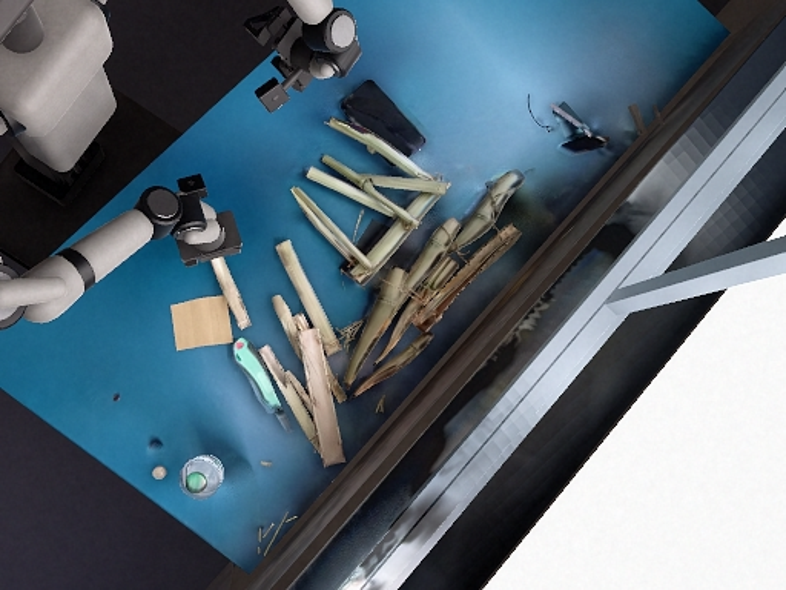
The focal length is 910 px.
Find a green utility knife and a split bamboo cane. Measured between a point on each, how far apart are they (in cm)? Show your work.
Green utility knife: pixel (243, 360), depth ≈ 161.1 cm
Split bamboo cane: pixel (287, 389), depth ≈ 161.1 cm
Difference in the image plane ≈ 9.4 cm
Depth difference = 161.1 − 161.1 = 0.0 cm
Straight-line distance = √(difference in the image plane² + depth difference²) = √(9.4² + 0.0²) = 9.4 cm
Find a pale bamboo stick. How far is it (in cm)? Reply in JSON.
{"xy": [223, 269], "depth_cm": 162.2}
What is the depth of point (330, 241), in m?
1.672
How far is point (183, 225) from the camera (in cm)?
136.8
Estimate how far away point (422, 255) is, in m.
1.673
